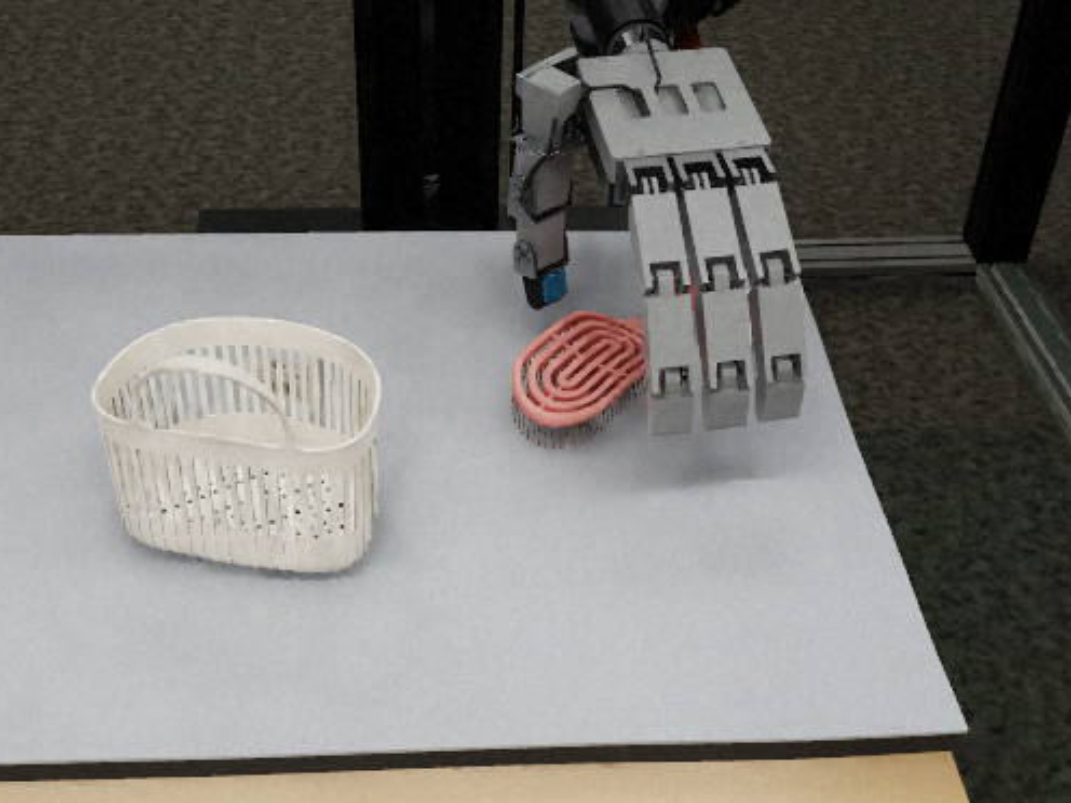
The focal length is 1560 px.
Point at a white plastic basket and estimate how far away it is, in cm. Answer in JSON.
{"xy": [191, 467], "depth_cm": 86.0}
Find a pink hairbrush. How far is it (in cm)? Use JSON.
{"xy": [603, 350], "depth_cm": 103.3}
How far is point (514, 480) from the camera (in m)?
0.979
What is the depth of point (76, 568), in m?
0.906
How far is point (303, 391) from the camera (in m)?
0.949
